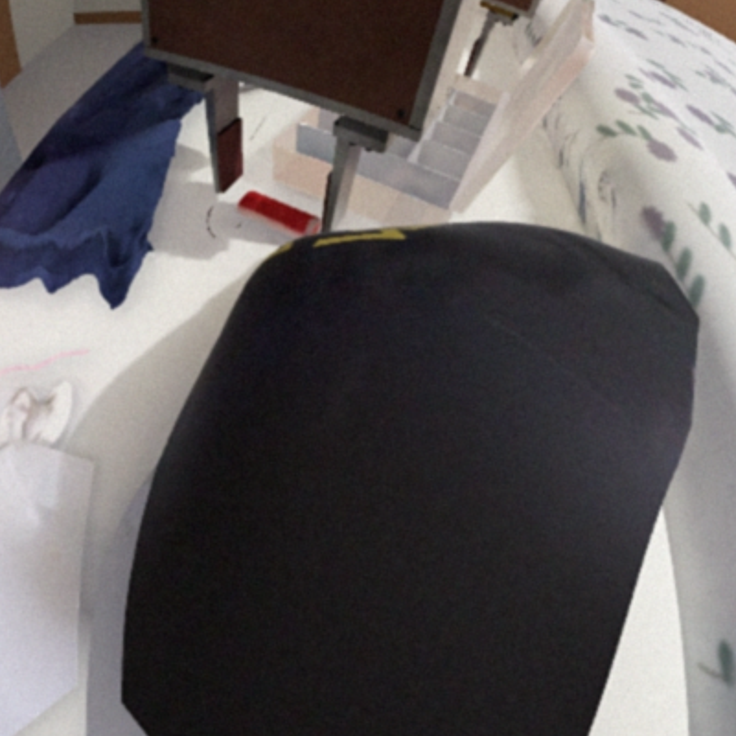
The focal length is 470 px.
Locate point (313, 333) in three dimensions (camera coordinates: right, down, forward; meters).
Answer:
(-0.016, -0.010, 0.134)

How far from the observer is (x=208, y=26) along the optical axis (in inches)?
6.22

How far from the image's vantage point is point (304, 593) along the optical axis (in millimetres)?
105

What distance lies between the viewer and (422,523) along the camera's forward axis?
4.35 inches

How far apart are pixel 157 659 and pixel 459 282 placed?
0.15 metres

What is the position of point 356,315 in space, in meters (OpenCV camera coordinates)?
(-0.003, -0.015, 0.134)

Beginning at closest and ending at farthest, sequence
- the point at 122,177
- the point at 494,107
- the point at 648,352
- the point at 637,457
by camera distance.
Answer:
the point at 637,457
the point at 648,352
the point at 122,177
the point at 494,107

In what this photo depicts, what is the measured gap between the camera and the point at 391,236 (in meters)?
0.15

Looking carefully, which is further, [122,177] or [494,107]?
[494,107]

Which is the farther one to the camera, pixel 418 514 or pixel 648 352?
pixel 648 352

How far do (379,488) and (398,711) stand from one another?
2.28 inches

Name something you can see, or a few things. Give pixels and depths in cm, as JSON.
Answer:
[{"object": "crumpled white tissue", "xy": [39, 425], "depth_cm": 18.5}, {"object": "red thread spool", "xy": [284, 223], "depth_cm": 26.2}, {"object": "navy blue cloth", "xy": [28, 234], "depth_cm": 22.4}, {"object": "black garment", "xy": [328, 455], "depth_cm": 11.7}, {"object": "white paper sheet", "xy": [46, 519], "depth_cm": 16.8}]

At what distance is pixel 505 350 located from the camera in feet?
0.42

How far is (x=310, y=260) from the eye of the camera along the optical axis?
156 mm

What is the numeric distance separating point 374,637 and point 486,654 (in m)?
0.03

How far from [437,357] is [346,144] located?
0.13 meters

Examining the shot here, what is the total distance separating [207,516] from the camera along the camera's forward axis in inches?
4.75

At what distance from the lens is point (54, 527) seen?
0.17 metres
